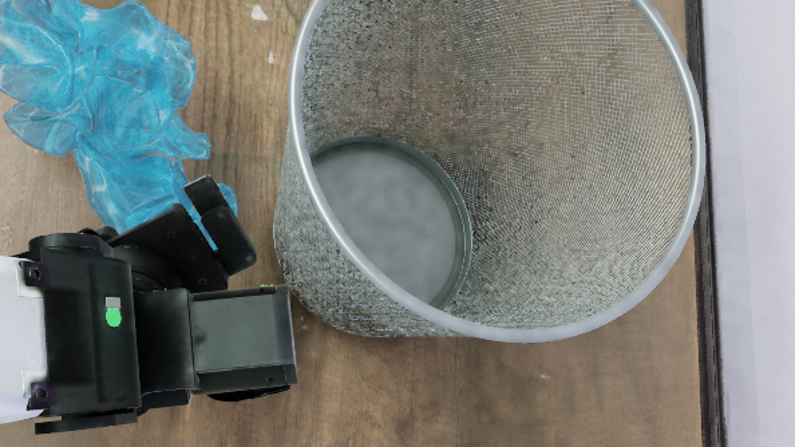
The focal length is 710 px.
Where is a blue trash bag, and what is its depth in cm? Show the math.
Location: (103, 83)
Edge pixels: (57, 156), (178, 33)
Apparent size = sqrt((178 - 57)**2 + (156 - 33)**2) = 173 px
True size ~ 12.9 cm
Distance from the camera = focal length * true size / apparent size = 710 * 12.9 / 173 = 52.9 cm
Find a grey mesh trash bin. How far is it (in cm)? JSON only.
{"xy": [360, 198], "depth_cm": 62.8}
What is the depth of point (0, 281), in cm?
26.2
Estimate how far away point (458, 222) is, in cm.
64.9
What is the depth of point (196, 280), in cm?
46.6
